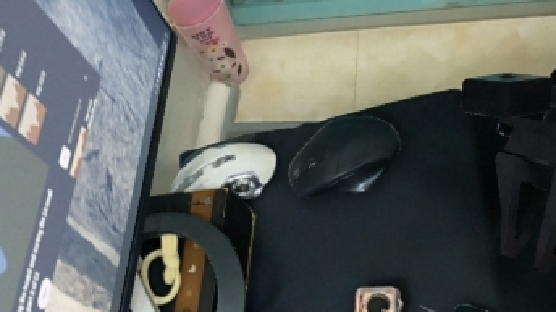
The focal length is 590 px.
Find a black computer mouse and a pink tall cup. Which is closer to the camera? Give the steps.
Black computer mouse: pixel (336, 156), depth ≈ 61.7 cm
Pink tall cup: pixel (222, 46), depth ≈ 98.8 cm
Compare the depths: 61.7 < 98.8
Closer: black computer mouse
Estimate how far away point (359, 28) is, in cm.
105.5
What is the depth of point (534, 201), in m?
0.47
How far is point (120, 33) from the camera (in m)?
0.51
